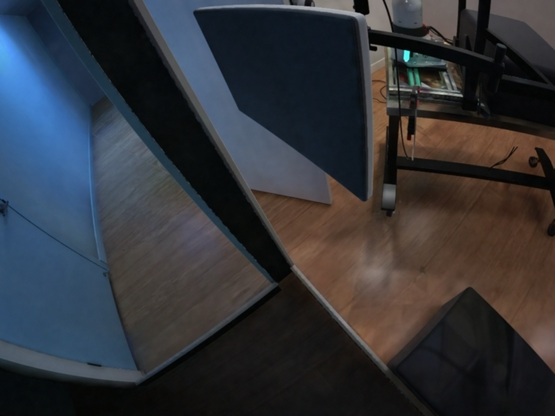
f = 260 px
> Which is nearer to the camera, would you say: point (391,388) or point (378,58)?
point (391,388)
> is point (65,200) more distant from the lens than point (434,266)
yes
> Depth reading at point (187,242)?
1.59 meters
